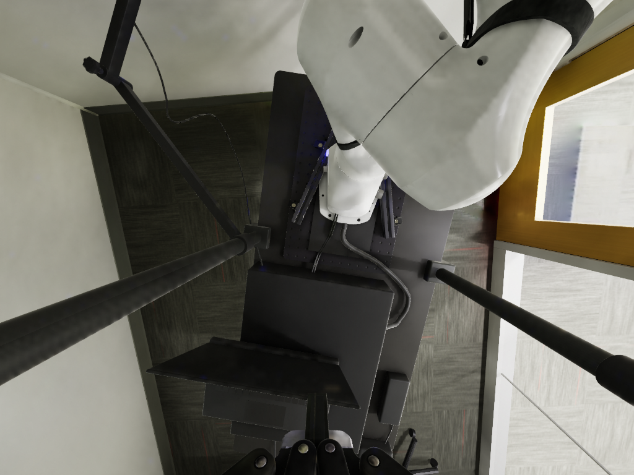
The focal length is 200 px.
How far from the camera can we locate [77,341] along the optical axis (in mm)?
144

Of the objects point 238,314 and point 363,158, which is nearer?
point 363,158

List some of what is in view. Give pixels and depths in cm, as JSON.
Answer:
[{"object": "power brick", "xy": [390, 410], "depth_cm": 62.5}, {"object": "laptop", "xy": [277, 372], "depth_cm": 40.0}]

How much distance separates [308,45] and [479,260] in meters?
1.799

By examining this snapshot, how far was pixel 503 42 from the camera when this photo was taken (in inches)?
5.58

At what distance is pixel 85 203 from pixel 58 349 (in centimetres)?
173.6

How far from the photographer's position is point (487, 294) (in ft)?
1.326

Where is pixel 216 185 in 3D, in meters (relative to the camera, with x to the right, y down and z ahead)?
(-0.709, -0.364, 1.433)

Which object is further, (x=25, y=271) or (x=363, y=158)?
(x=25, y=271)

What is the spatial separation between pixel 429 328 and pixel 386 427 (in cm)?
110.9

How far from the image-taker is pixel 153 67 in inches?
38.51

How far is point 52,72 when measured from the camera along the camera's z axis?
0.960 metres

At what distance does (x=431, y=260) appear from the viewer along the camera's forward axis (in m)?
0.586

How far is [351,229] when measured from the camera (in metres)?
0.560

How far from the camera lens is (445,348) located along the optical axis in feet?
5.241

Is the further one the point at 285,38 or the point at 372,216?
the point at 285,38

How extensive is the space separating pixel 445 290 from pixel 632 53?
135.5 centimetres

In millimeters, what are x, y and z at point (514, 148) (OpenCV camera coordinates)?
(166, -75, 170)
